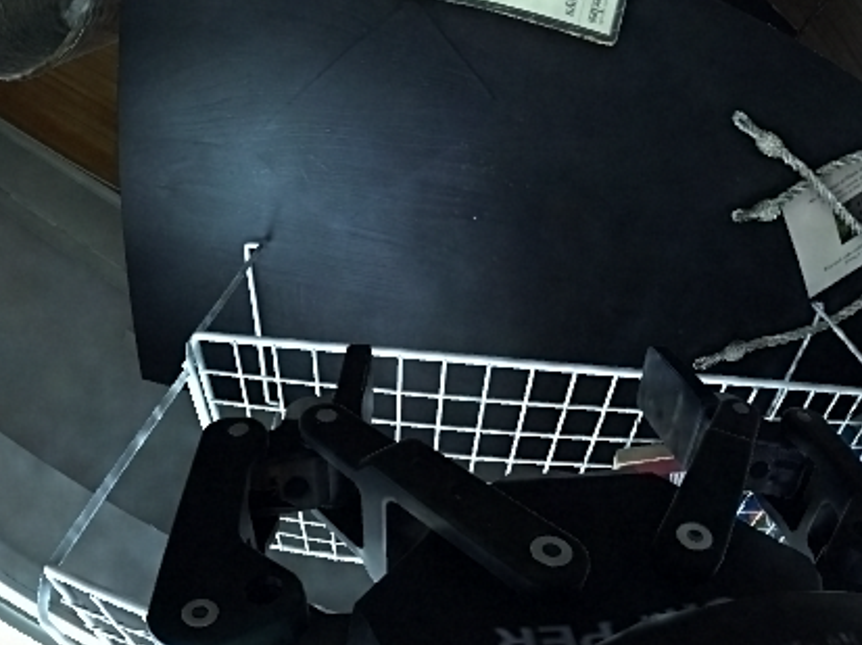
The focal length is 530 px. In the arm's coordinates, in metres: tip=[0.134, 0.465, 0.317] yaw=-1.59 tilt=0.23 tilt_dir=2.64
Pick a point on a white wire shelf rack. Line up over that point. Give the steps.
White wire shelf rack: at (531, 362)
Going straight down, the gripper lands at: (481, 135)
Gap right in the image: about 0.032 m
Gap up in the image: about -0.090 m
Image right, in the arm's axes = (cos(yaw), sin(yaw)) = (cos(-1.59), sin(-1.59)) = (-0.019, -1.000)
Image up, in the arm's axes = (-sin(yaw), cos(yaw)) = (1.000, -0.019)
Move = gap right * image right + gap up * image up = 0.032 * (-0.019, -1.000) + (-0.090) * (1.000, -0.019) = (-0.091, -0.030) m
Goal = tip + move = (0.134, 0.465) + (-0.091, -0.030) = (0.043, 0.435) m
Distance to move = sqrt((-0.091)^2 + (-0.030)^2) = 0.096 m
Lined up before moving (within 0.02 m)? 0.096 >= 0.02, so no
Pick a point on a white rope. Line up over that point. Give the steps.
White rope: at (767, 209)
Going straight down, the gripper lands at: (481, 135)
Gap right in the image: about 0.268 m
Gap up in the image: about -0.027 m
Image right, in the arm's axes = (cos(yaw), sin(yaw)) = (cos(-1.59), sin(-1.59)) = (-0.019, -1.000)
Image up, in the arm's axes = (-sin(yaw), cos(yaw)) = (1.000, -0.019)
Move = gap right * image right + gap up * image up = 0.268 * (-0.019, -1.000) + (-0.027) * (1.000, -0.019) = (-0.032, -0.267) m
Goal = tip + move = (0.134, 0.465) + (-0.032, -0.267) = (0.102, 0.198) m
Distance to move = sqrt((-0.032)^2 + (-0.267)^2) = 0.269 m
Lined up before moving (within 0.02 m)? 0.269 >= 0.02, so no
